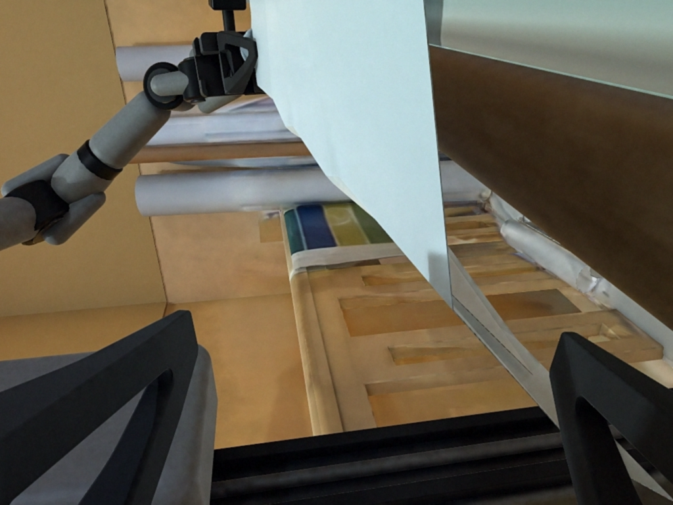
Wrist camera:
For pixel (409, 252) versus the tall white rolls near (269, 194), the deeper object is the tall white rolls near (269, 194).
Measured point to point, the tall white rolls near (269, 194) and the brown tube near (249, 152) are 18.0 cm apart.
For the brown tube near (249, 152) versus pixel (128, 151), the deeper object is the brown tube near (249, 152).
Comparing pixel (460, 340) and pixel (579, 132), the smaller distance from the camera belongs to pixel (579, 132).
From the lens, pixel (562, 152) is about 20.7 cm away.
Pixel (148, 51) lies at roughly 152.4 cm from the camera.
